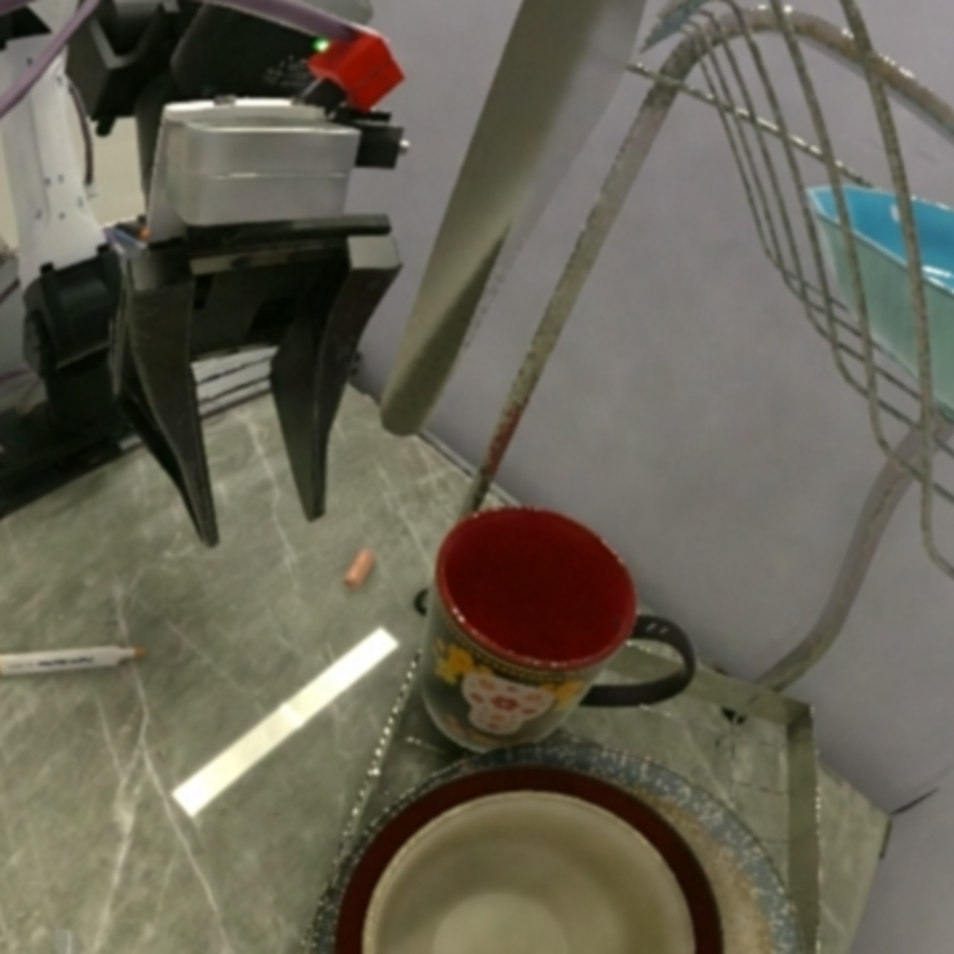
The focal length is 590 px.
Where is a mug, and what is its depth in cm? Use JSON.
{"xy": [515, 573], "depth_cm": 36.7}
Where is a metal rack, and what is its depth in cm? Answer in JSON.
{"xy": [801, 716], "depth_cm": 40.9}
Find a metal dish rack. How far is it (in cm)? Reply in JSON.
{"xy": [428, 330], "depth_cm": 2.0}
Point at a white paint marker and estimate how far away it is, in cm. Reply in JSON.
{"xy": [115, 656], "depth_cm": 31.5}
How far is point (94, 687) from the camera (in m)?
0.305
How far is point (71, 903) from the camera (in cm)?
22.3
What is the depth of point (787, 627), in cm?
46.5
